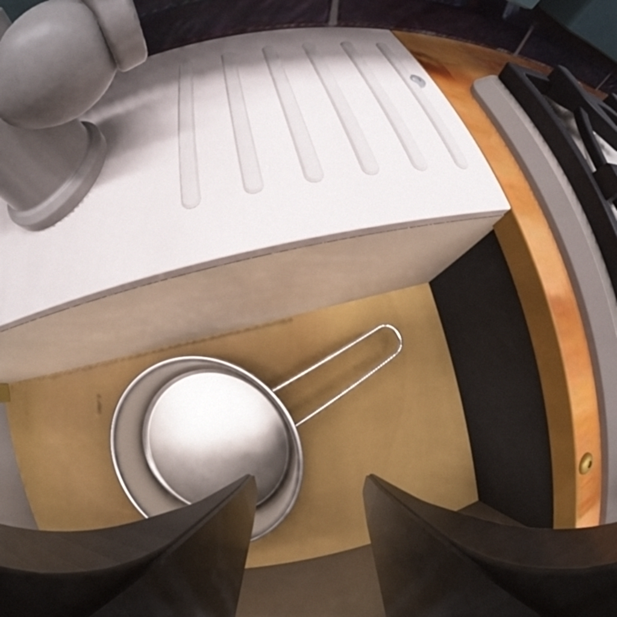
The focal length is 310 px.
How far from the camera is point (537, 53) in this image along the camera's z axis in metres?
0.124

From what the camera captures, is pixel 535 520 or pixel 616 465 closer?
pixel 616 465

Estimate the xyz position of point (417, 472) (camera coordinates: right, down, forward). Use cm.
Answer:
(6.5, 9.8, 15.8)

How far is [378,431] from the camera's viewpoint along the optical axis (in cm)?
16.3

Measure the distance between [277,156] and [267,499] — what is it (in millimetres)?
169

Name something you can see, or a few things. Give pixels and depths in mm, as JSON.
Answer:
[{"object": "tap lever", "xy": [132, 49], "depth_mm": 51}]

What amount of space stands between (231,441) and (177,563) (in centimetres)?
13.1

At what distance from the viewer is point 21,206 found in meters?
0.069

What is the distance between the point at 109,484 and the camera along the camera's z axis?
0.149 m

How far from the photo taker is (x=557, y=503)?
8.2cm

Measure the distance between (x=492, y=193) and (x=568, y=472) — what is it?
11.4 centimetres

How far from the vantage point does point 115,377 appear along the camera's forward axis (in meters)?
0.164

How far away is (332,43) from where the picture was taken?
0.110 metres

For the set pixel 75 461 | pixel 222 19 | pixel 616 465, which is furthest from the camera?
pixel 75 461

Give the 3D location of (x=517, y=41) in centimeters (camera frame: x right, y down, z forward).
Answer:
(14.4, -18.4, 11.8)

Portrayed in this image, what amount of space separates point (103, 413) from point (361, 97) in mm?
222

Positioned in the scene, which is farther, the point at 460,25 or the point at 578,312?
the point at 460,25

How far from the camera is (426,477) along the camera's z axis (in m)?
0.157
